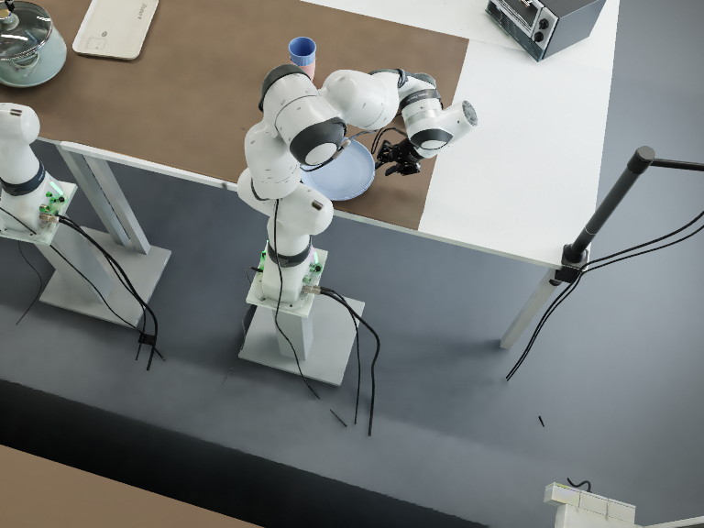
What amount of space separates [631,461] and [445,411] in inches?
26.67

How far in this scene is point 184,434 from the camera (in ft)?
7.41

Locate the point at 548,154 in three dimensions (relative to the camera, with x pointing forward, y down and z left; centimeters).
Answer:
(194.8, -33.7, -60.5)

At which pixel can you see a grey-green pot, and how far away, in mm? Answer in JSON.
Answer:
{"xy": [21, 69], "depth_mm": 1908}

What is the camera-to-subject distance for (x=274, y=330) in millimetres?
2429

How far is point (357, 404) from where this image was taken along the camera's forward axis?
7.627 feet

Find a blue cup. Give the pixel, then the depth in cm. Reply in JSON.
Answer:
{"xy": [300, 51], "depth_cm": 198.2}

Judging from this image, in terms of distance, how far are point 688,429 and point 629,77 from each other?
1.72 meters

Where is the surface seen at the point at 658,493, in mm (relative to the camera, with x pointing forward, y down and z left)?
(2221, 805, -1075)

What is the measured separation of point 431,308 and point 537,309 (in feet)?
1.69

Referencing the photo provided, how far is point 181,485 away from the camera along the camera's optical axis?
2180mm

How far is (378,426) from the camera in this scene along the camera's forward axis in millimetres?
2295

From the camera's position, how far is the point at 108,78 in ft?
6.65

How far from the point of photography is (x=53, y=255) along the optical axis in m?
2.11

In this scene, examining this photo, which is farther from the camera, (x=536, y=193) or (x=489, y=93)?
(x=489, y=93)

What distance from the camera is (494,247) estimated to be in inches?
70.51

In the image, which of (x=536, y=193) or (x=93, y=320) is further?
(x=93, y=320)

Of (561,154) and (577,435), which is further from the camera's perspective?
(577,435)

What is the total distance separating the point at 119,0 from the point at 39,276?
1061mm
